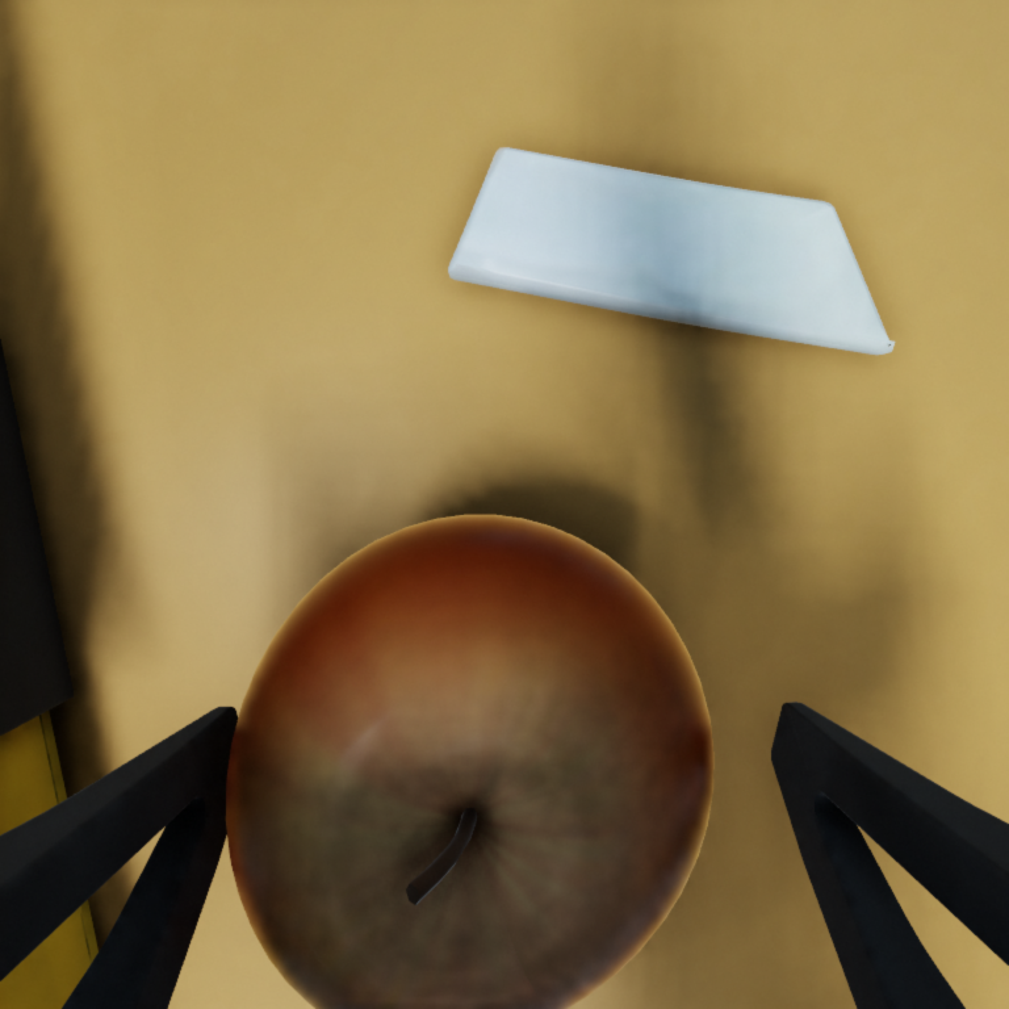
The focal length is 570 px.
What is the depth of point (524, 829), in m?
0.075
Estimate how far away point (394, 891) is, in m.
0.072
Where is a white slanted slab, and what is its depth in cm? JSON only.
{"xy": [531, 234], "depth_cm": 12.6}
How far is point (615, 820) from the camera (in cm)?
7.3
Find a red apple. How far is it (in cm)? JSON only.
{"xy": [532, 693], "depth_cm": 7.3}
